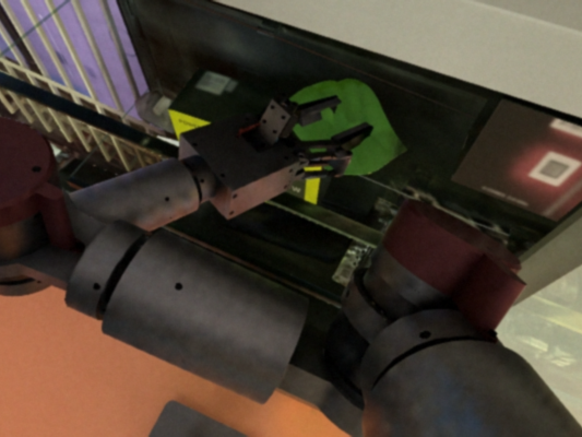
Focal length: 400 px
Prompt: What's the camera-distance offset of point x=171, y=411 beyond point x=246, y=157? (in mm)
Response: 1262mm farther.

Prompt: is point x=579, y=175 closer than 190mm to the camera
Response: no

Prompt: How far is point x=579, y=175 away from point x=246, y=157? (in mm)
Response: Looks like 331mm.

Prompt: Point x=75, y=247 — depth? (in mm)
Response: 254mm.

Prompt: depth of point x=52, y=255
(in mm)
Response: About 250mm.

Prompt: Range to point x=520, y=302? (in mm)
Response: Its depth is about 357mm.

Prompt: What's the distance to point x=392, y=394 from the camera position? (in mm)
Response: Approximately 158mm.

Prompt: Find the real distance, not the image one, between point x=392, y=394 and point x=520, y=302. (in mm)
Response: It's about 259mm.

